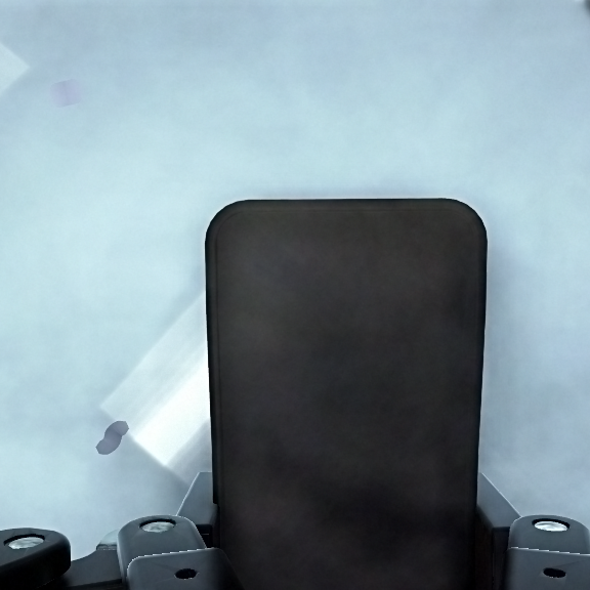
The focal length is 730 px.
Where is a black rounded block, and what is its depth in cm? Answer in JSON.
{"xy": [365, 461], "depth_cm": 13.1}
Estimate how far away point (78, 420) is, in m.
0.163
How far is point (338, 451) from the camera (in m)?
0.131
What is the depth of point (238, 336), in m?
0.131
